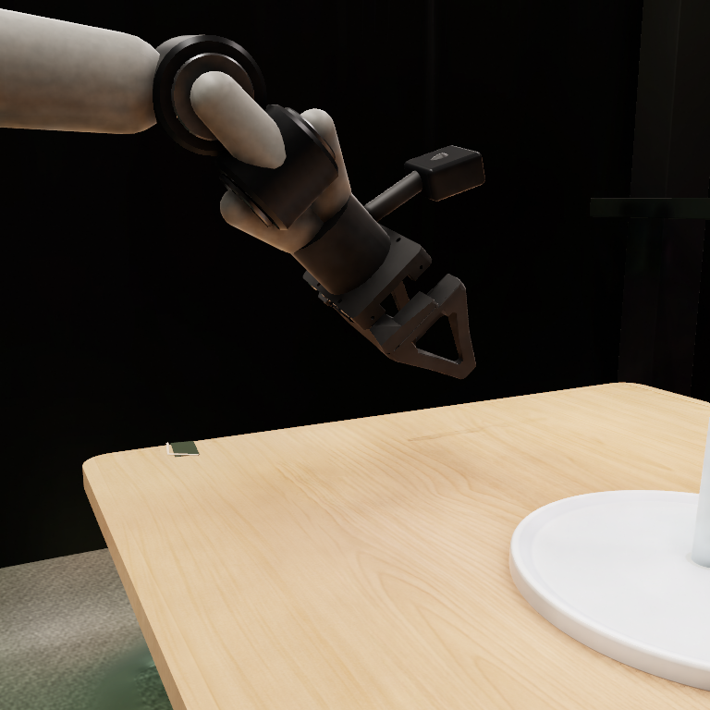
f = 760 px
> I want to know how far point 460,681 is from the camera.
A: 32.8 cm
B: 66.5 cm
A: 32.8 cm
> Could you tell me how far apart point 141,154 and point 654,431 really are?
A: 61.7 cm
B: 99.9 cm
C: 161.7 cm
B: 99.9 cm
> How far off is point 142,320 from point 460,681?
A: 50.7 cm
B: 115.6 cm
C: 76.6 cm
B: 115.6 cm
> For the log: distance between point 232,492 and point 533,253?
A: 89.5 cm
B: 59.8 cm
C: 40.0 cm
D: 133.8 cm
D: 133.8 cm
> How far from the camera would you say point 232,492 is?
A: 36.0 cm
B: 122.3 cm
C: 54.1 cm
D: 81.4 cm
C: 54.1 cm
> What's the range from the camera to point 142,320?
A: 31.4 cm
B: 65.9 cm
C: 289.8 cm
D: 138.2 cm
D: 138.2 cm
> Point 141,154 is less than 200 cm from camera, true?
A: Yes
B: No
A: Yes
